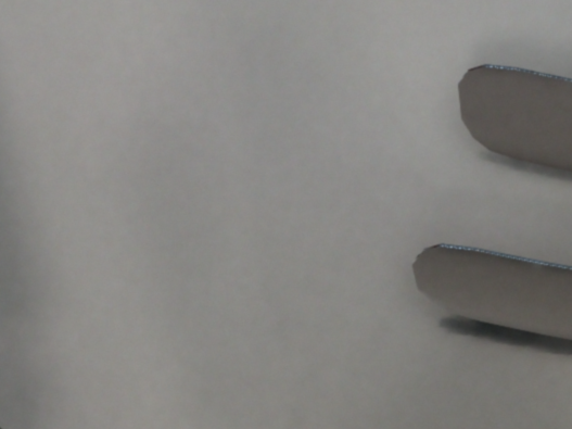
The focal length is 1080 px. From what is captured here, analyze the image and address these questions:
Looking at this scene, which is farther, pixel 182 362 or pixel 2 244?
pixel 2 244

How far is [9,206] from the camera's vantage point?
12.34 inches

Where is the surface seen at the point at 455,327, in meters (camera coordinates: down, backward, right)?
(0.028, -0.271, 0.043)

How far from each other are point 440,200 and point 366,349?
0.149 feet

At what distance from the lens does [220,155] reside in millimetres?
307

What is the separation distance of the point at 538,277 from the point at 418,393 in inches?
1.99

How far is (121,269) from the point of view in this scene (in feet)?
0.975

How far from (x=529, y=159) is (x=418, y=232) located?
3.5cm

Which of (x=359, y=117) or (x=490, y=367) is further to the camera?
(x=359, y=117)

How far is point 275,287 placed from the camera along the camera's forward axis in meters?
0.286

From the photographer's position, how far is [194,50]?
325mm

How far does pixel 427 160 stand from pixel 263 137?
0.047m

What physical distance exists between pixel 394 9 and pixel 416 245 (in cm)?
7.7

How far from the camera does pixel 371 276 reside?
0.282 metres

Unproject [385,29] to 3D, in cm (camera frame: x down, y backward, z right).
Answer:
(-5.4, -31.5, 2.9)

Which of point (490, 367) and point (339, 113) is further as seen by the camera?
point (339, 113)

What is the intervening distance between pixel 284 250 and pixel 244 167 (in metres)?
0.029

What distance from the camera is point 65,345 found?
0.291 m

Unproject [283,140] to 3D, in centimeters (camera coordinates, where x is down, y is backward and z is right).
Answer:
(-2.1, -30.5, -0.1)

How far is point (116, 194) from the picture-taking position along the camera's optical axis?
30.8 centimetres

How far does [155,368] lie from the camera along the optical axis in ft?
0.927
